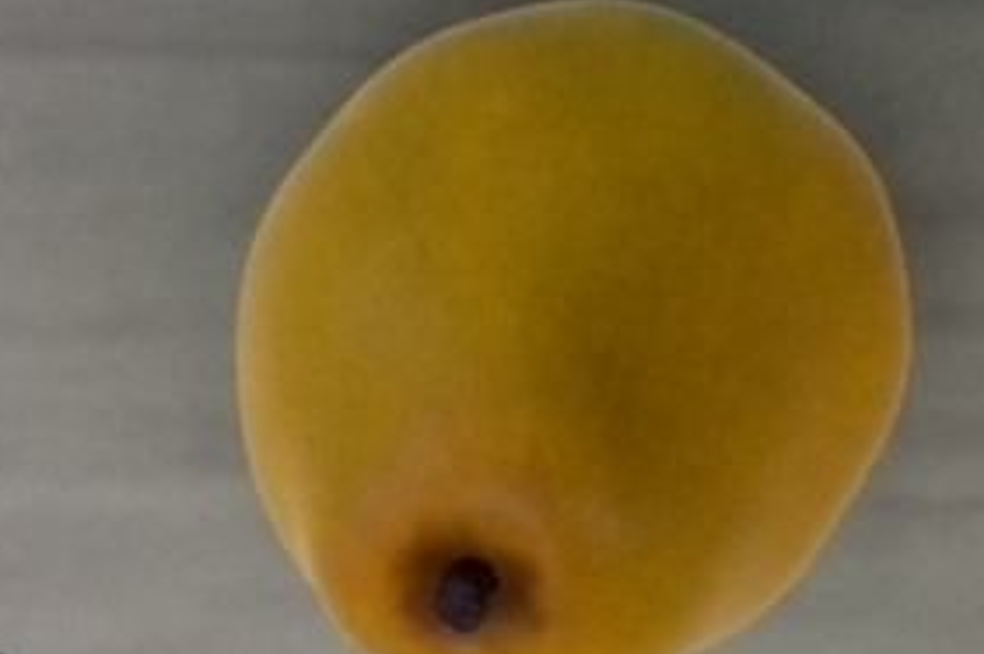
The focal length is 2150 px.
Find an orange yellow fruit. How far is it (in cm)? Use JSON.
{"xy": [688, 327], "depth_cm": 19.6}
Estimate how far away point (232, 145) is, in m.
0.255
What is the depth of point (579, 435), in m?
0.186
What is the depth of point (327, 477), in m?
0.196
